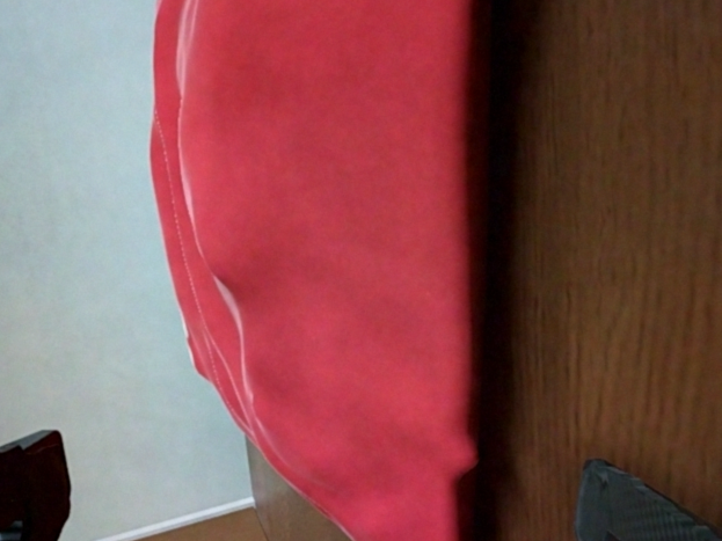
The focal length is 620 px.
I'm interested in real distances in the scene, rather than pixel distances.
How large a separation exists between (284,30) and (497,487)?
0.11 metres

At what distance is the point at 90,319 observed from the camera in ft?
1.54

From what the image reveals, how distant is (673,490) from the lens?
9.5cm

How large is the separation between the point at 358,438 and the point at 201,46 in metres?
0.08

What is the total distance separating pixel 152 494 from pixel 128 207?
235mm

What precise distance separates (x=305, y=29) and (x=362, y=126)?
0.062 feet

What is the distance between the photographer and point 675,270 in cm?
8.8

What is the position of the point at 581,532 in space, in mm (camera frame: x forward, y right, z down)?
(103, 37, 44)

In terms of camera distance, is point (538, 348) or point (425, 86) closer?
point (425, 86)

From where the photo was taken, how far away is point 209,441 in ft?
1.70

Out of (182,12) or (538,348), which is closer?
(538,348)

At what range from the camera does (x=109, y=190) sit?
46.3cm

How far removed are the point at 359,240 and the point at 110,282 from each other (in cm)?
41.0

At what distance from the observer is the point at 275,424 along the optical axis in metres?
0.14

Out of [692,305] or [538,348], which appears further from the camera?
[538,348]

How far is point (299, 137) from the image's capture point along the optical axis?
109 millimetres

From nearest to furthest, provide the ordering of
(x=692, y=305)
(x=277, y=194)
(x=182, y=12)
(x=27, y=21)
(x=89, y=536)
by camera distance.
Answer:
(x=692, y=305), (x=277, y=194), (x=182, y=12), (x=27, y=21), (x=89, y=536)

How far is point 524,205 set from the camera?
11.8cm

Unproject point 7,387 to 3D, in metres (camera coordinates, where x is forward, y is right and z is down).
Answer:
(0.455, -0.262, 0.087)

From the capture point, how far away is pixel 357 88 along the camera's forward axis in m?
0.10

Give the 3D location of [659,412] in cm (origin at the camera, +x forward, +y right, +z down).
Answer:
(9.5, 4.6, 2.2)

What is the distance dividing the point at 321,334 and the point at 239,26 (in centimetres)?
5.9

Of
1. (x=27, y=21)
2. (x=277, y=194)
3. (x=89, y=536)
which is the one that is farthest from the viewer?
(x=89, y=536)
